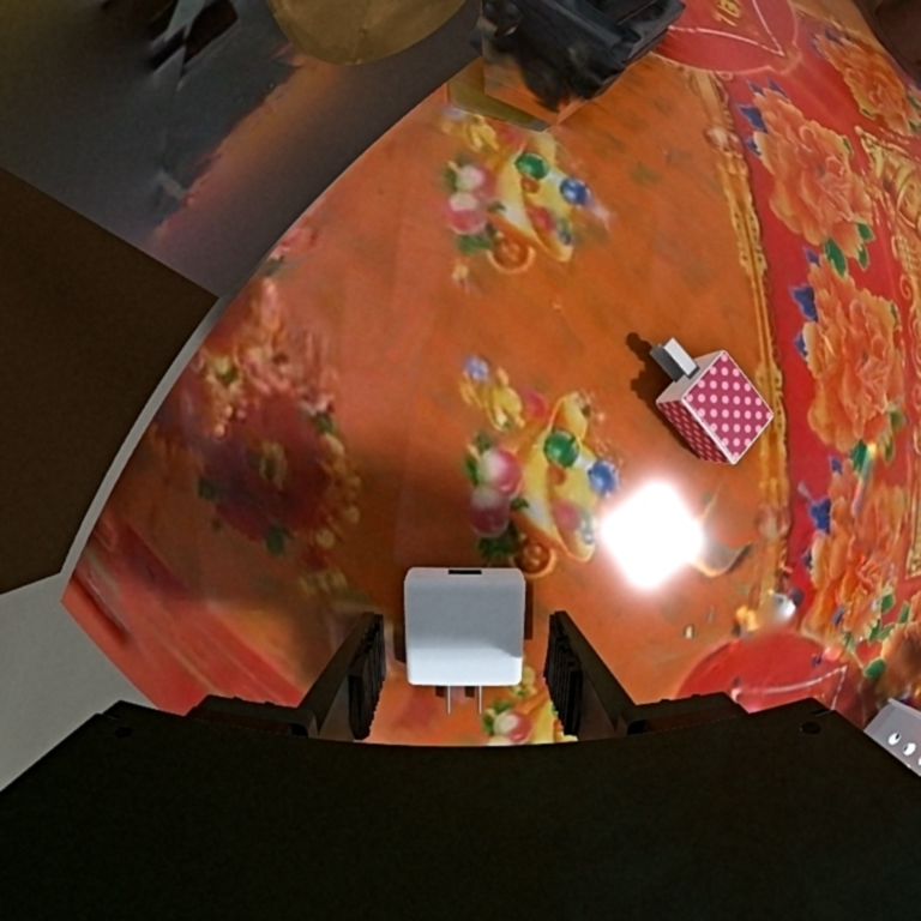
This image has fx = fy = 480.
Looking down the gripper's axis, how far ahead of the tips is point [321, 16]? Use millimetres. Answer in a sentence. The approach-axis offset between the TCP and point [321, 16] is 115 millimetres.
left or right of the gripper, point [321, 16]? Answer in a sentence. From the hand's current position, point [321, 16] is to the left.
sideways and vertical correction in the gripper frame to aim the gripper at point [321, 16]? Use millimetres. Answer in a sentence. To center point [321, 16] on the tool axis, the gripper moves 112 millimetres left and 413 millimetres up.
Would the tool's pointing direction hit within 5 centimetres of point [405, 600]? yep
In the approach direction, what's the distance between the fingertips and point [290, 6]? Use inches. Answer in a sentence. Counting only the direction the gripper points, point [290, 6] is ahead of the jaw tips by 3.3 inches.
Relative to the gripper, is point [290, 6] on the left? yep
